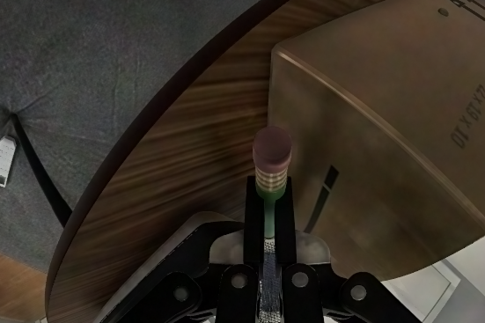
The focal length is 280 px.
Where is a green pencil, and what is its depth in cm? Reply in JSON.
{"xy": [278, 142], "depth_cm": 7.1}
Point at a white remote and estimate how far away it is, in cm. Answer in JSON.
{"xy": [1, 168], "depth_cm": 41.5}
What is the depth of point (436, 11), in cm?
14.3
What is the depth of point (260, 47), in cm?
10.4
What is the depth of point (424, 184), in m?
0.080
